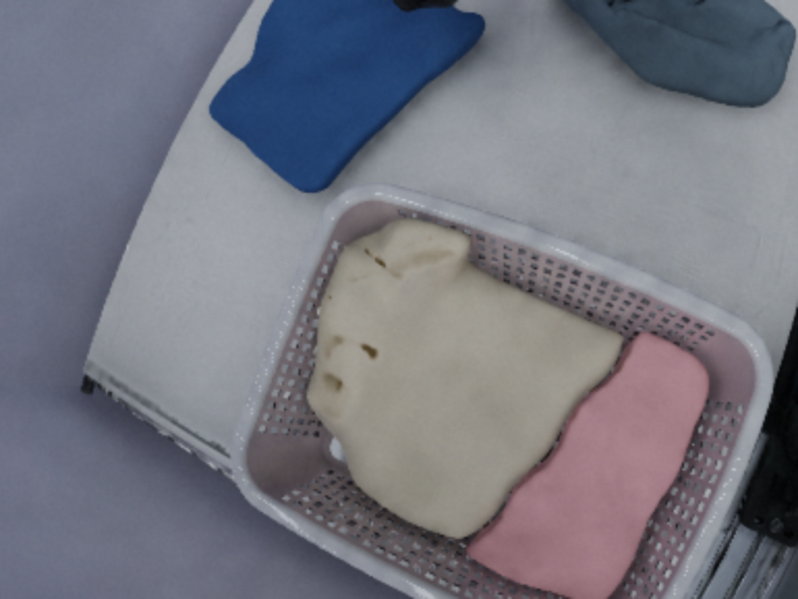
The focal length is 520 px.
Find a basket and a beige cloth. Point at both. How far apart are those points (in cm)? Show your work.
Basket: at (251, 454), depth ≈ 40.3 cm
Beige cloth: at (475, 384), depth ≈ 40.0 cm
Difference across the image ≈ 18.6 cm
Depth difference = 40.3 - 40.0 = 0.3 cm
Total distance = √(difference across the image² + depth difference²) = √(18.6² + 0.3²) = 18.6 cm
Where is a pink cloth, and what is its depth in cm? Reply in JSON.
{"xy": [542, 527], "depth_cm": 37.5}
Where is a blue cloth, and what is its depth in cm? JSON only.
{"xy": [314, 90], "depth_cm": 47.1}
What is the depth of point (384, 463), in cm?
41.9
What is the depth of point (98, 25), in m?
0.409
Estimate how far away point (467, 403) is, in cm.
39.8
